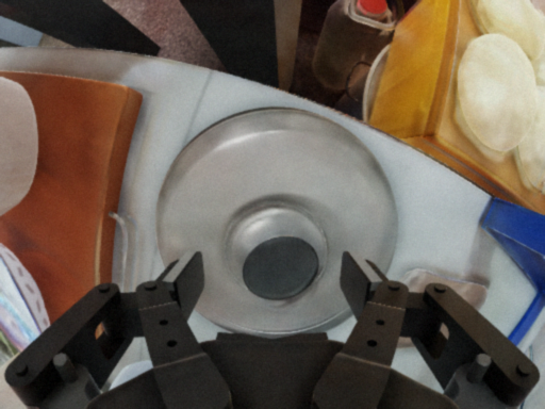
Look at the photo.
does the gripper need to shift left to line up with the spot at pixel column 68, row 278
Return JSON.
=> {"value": true}
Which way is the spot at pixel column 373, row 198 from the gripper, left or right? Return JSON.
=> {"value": "right"}
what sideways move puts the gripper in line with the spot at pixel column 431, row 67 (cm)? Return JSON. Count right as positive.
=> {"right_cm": 20.6}
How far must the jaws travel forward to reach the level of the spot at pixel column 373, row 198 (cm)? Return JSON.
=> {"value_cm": 4.1}
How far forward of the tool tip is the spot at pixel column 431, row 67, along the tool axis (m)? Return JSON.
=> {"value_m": 0.152}
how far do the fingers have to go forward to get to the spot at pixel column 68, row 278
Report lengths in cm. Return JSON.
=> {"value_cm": 4.4}
